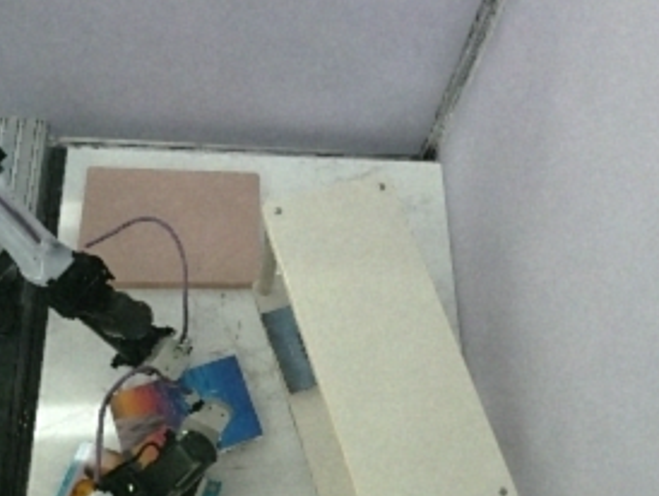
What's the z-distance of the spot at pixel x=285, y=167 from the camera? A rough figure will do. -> 1.7 metres
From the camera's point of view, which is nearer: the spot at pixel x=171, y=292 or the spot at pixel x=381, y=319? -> the spot at pixel x=381, y=319
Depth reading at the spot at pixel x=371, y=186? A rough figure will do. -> 1.3 metres
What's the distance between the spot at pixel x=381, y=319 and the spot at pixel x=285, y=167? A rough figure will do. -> 0.6 metres
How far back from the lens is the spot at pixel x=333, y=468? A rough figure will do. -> 1.4 metres
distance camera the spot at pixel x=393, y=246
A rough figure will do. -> 1.2 metres
